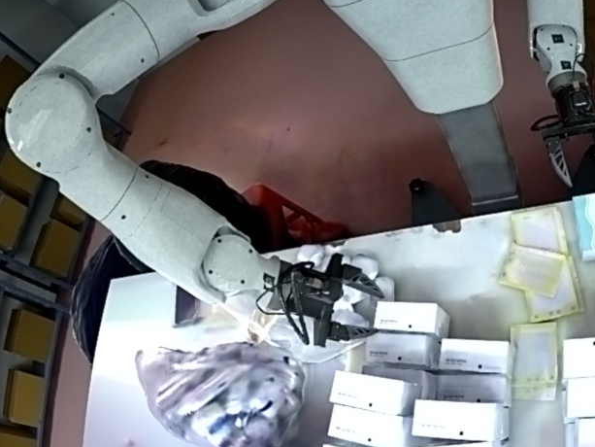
Is point column 204, row 418 or is the yellow-bordered sheet @ column 529, row 368 the farther one from the camera?

Point column 204, row 418, by depth.

Which is nearer to the camera, would you say: the yellow-bordered card @ column 545, row 228 or the stacked box @ column 592, row 355?

Closer: the stacked box

Point column 412, row 316 is how far from the camera?

Estimated at 59.3 cm.

Roughly how far is the stacked box @ column 592, row 355 from the yellow-bordered sheet @ column 529, row 368 in the actual scene?

Estimated: 19.2 cm.

Tell me the distance from the camera to point column 557, row 227.

Roughly 58.7 cm from the viewpoint.

Which has the larger distance to the camera, point column 454, row 68 or point column 107, row 34?

Looks like point column 454, row 68.

How far away from the viewer does point column 90, row 354 sit?

The depth is 151.2 cm.

Give the 3D distance separating the yellow-bordered card @ column 545, row 228 and point column 412, row 316.

That's roughly 28.5 cm.

